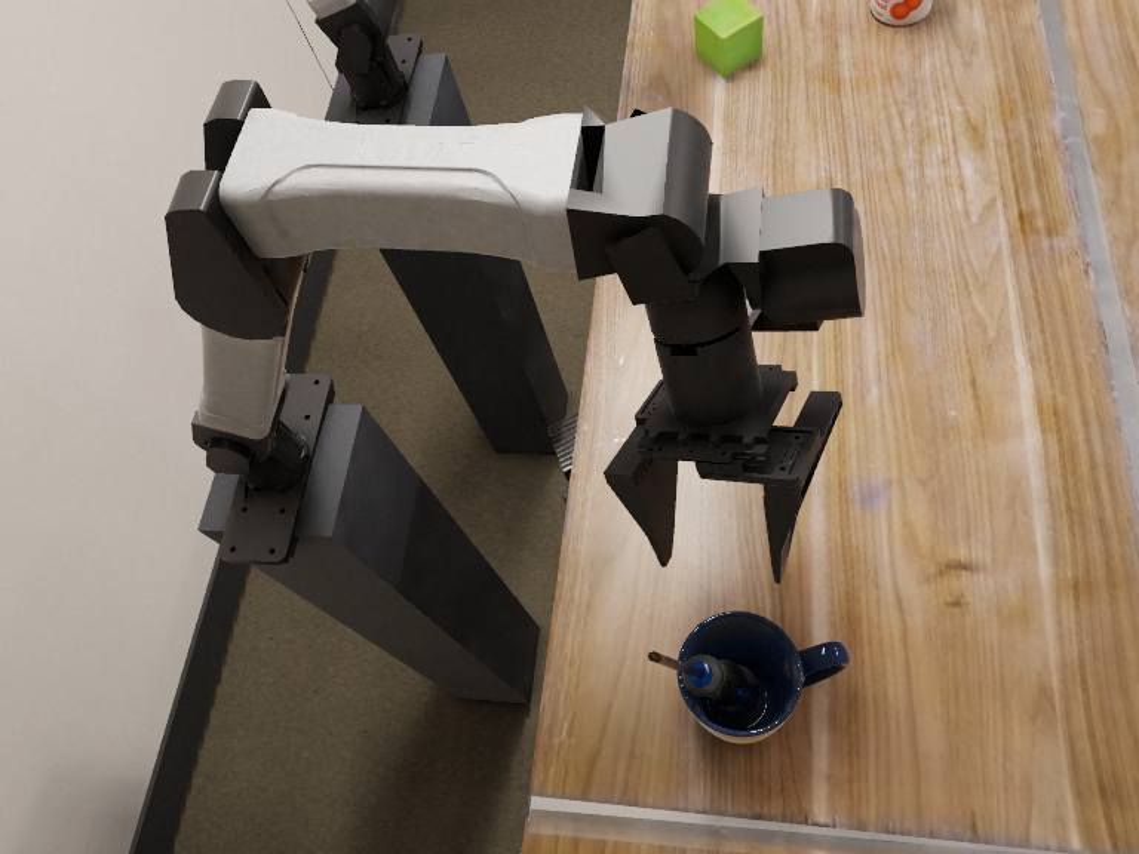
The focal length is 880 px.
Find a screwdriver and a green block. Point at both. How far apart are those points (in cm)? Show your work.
Screwdriver: at (705, 678), depth ≈ 59.1 cm
Green block: at (717, 43), depth ≈ 96.8 cm
Offset in the image plane ≈ 59.4 cm
Depth offset = 96.8 − 59.1 = 37.7 cm
Straight-line distance = √(offset in the image plane² + depth offset²) = √(59.4² + 37.7²) = 70.4 cm
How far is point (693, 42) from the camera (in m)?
1.036
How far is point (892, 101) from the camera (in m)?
0.943
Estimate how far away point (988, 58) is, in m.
0.947
